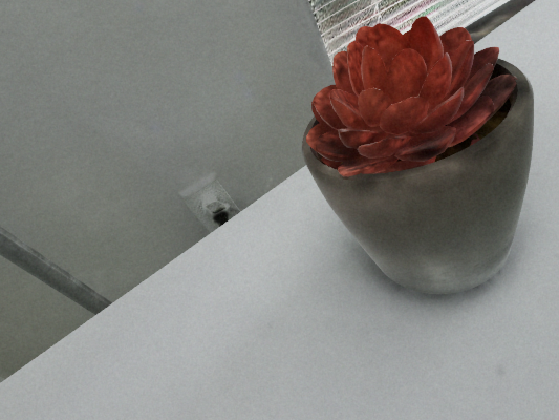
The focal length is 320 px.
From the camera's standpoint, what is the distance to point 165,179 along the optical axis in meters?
0.560

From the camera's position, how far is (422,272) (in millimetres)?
91

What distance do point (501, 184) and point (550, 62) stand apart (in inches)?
5.79

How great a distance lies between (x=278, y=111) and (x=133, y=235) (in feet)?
1.077

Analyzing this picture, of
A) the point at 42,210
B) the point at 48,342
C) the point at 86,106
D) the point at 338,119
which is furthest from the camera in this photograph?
the point at 48,342

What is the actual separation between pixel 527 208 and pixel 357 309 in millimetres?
69

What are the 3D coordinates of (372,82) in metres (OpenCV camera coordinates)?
(0.023, -0.031, 0.073)

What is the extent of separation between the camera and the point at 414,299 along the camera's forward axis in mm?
104

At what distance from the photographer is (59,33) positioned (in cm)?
42.2

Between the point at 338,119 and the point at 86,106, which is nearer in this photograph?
the point at 338,119

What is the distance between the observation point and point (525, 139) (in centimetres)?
6.5

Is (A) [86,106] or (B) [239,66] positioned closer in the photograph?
(A) [86,106]

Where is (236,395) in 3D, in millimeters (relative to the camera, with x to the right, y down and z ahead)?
(-12, 58, 112)

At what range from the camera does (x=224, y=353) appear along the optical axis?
0.126 meters

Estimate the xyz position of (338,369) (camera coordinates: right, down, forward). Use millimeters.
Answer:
(20, 47, 102)

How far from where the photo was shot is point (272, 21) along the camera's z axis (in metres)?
0.504

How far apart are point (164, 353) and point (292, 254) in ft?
0.207

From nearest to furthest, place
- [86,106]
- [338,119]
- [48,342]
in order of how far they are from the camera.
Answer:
[338,119] → [86,106] → [48,342]

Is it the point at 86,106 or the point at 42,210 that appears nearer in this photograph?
the point at 86,106

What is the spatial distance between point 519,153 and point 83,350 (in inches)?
7.34

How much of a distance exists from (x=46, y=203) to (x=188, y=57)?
0.971ft

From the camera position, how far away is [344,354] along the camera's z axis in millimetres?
104

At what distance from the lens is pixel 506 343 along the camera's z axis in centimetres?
8.4
